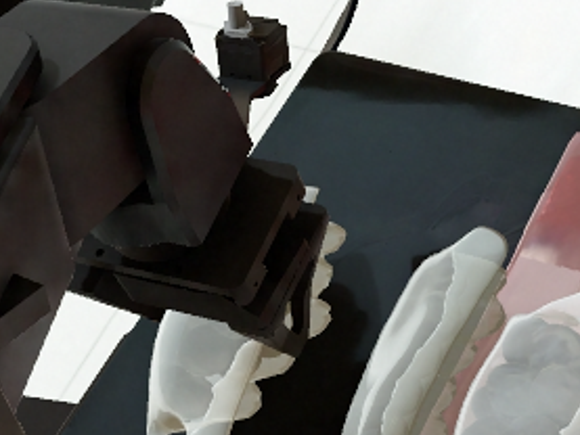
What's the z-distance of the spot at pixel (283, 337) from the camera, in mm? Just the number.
602
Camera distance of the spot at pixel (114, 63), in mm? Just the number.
480
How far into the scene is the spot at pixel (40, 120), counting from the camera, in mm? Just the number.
450
